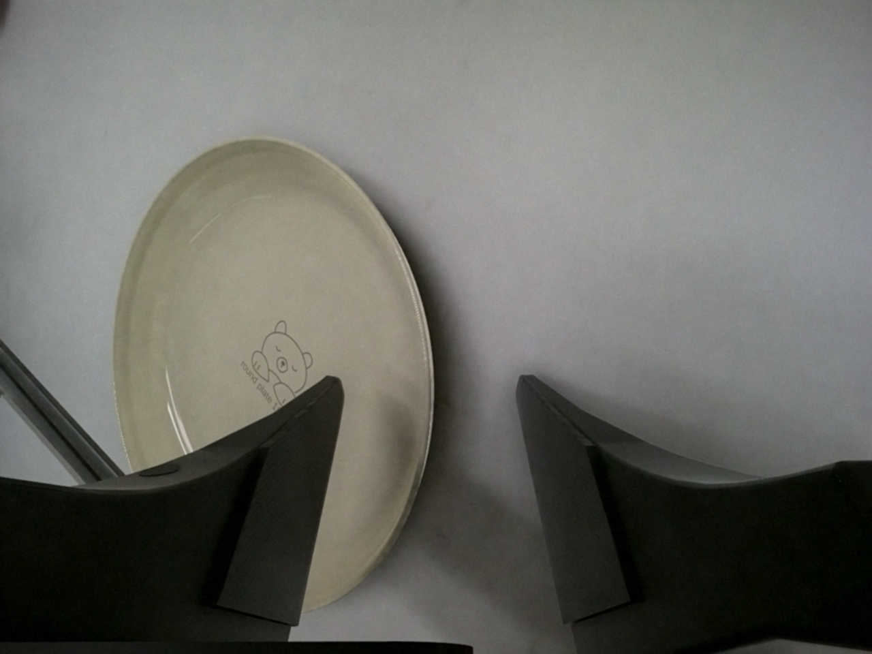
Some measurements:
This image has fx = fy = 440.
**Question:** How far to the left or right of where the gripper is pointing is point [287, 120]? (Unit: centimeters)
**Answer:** left by 7.0 centimeters

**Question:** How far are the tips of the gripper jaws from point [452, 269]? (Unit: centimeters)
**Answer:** about 4.5 centimeters

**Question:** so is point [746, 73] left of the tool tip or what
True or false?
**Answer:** false

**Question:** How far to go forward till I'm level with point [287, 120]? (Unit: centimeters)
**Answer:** about 13.0 centimeters

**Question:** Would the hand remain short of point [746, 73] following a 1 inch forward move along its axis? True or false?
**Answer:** true

